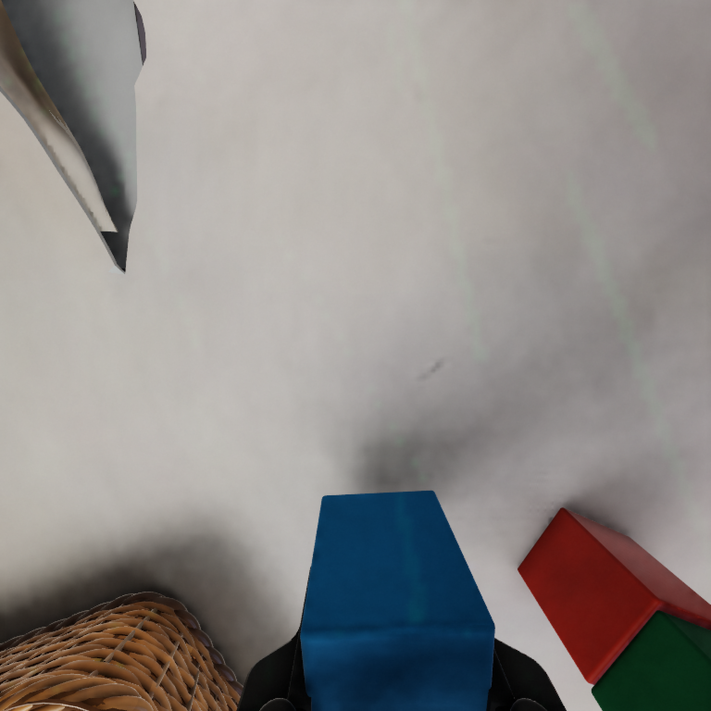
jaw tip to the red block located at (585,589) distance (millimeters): 103
